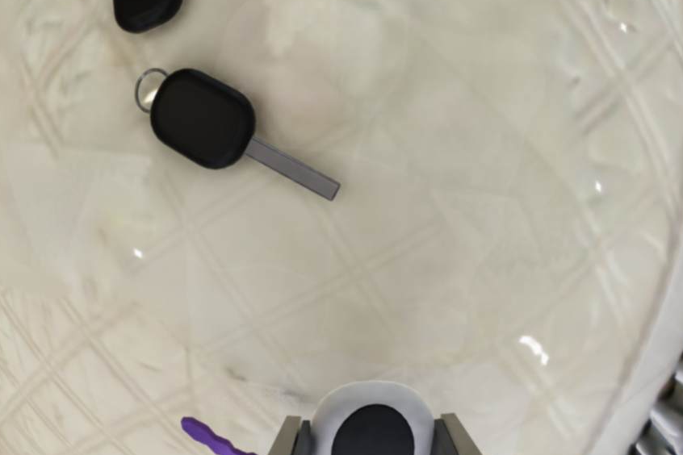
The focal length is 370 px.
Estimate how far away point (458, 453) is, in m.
0.068
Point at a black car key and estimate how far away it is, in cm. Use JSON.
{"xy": [152, 2], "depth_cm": 9.7}
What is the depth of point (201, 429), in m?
0.084
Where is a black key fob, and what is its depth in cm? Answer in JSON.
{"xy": [182, 107], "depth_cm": 10.1}
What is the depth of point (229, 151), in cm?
10.3
